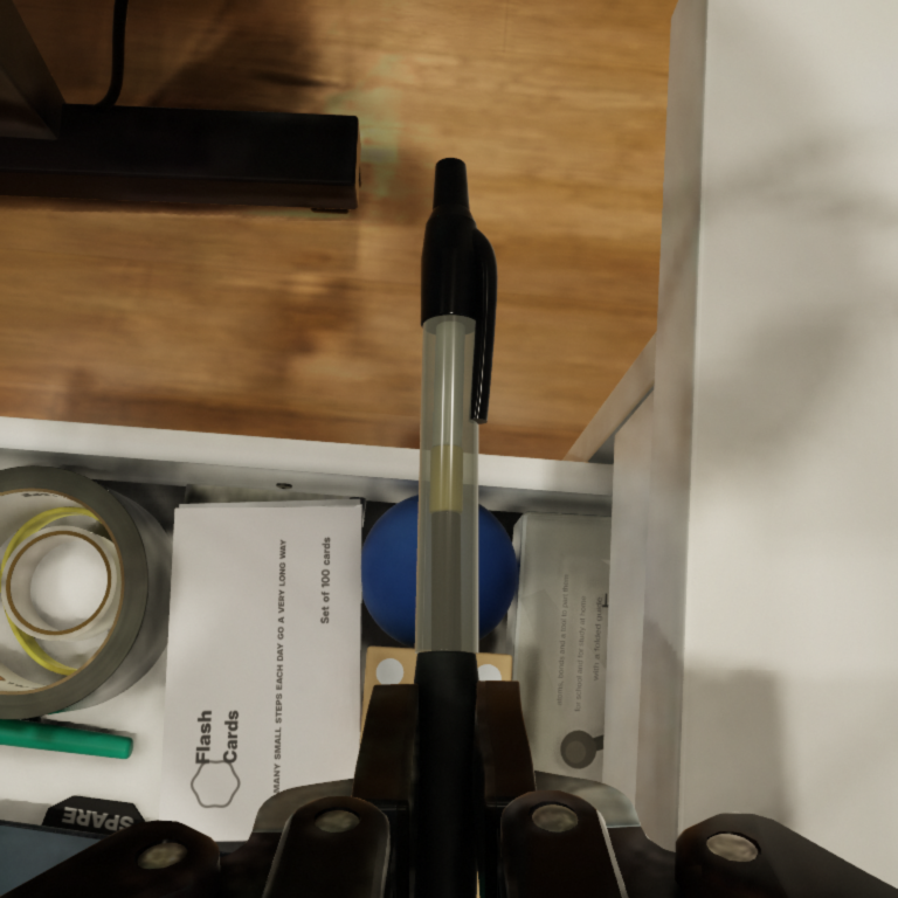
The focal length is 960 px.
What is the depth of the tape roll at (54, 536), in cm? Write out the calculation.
Real size ≈ 4.7 cm
Opposite edges: (61, 526), (61, 640)
Size in the image = 640 - 526 = 114 px
Depth = focal length * real size / size in the image = 960 * 4.7 / 114 = 39.6 cm
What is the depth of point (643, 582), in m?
0.28
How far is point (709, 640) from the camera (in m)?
0.18
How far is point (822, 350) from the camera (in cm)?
19.2
